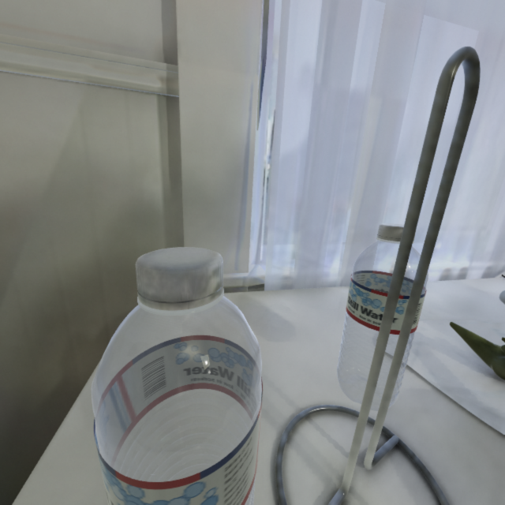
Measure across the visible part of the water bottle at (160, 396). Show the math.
True span ≈ 5.6 cm
Edges: (91, 396), (262, 396)
Span in the image = 262 - 91 = 171 px
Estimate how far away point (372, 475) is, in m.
0.173
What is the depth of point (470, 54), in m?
0.090
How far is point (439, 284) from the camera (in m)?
0.586
